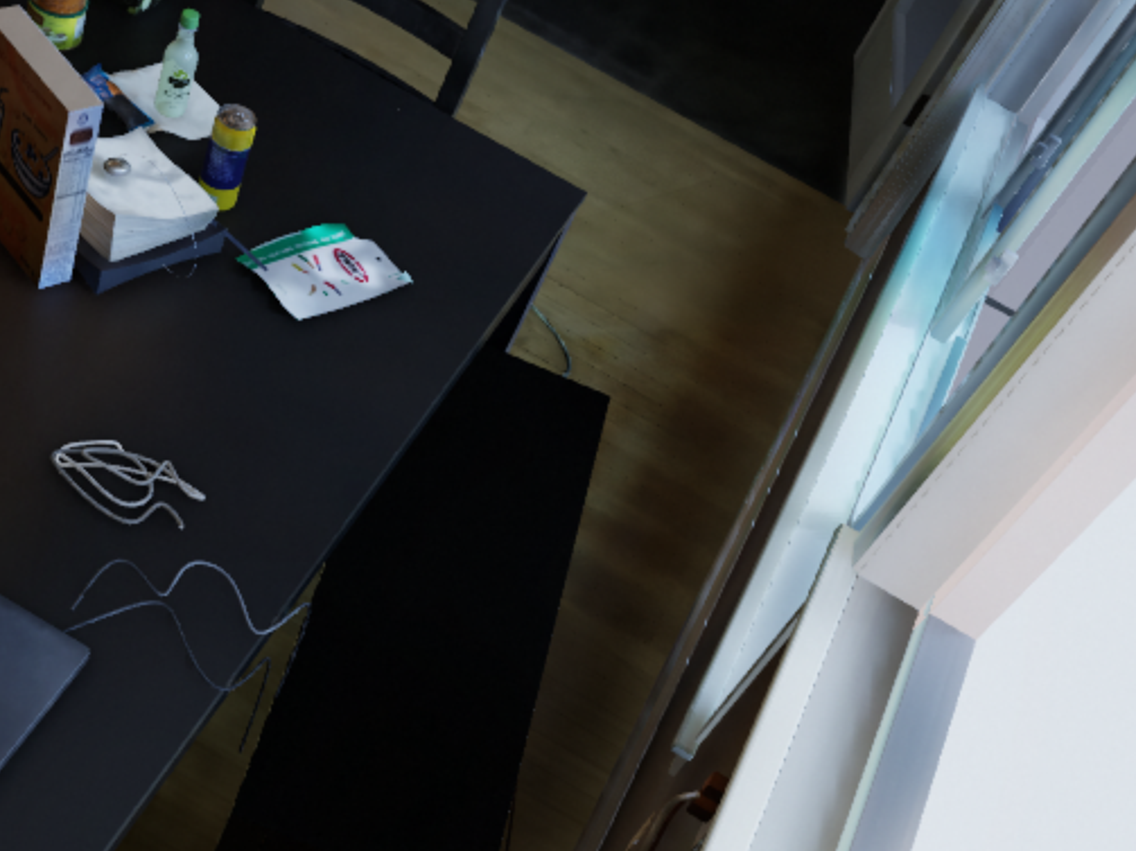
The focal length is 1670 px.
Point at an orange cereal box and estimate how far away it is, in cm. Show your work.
Pixel: (32, 211)
Edge pixels: (19, 263), (46, 36)
Size in the image = √((46 - 19)² + (263 - 36)²) = 229 px
Actual size ≈ 29.7 cm
Distance from the camera = focal length · actual size / size in the image = 1670 · 29.7 / 229 = 216.6 cm
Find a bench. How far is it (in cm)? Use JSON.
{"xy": [425, 813], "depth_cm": 222.3}
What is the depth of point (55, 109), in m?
1.97
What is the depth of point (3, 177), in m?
2.13
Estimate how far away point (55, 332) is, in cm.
212.6
